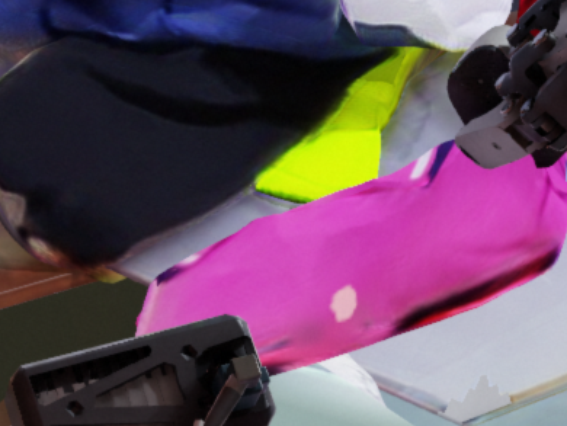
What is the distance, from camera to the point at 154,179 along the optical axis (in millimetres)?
1469

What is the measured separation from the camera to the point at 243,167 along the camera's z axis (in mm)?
1490

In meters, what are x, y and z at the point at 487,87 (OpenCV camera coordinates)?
(0.086, -0.052, 1.019)

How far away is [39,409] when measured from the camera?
0.65 metres

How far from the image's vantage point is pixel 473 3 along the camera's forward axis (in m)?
1.48

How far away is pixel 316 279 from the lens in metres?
1.02

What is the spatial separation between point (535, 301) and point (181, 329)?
784 mm

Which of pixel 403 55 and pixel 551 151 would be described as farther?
pixel 403 55

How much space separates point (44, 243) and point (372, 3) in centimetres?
24.7

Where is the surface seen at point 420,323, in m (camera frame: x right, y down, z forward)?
(0.059, 0.047, 1.042)

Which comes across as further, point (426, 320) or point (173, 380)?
point (426, 320)

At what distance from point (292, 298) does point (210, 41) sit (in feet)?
1.74

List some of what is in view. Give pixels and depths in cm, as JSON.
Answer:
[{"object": "black garment", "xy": [53, 137], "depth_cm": 147.0}]

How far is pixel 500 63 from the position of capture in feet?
3.32

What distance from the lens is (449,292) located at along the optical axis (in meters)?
1.03

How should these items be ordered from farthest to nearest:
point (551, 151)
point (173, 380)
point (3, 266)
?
point (3, 266), point (551, 151), point (173, 380)

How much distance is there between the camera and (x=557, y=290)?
143.7 centimetres

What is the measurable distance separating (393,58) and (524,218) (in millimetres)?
533
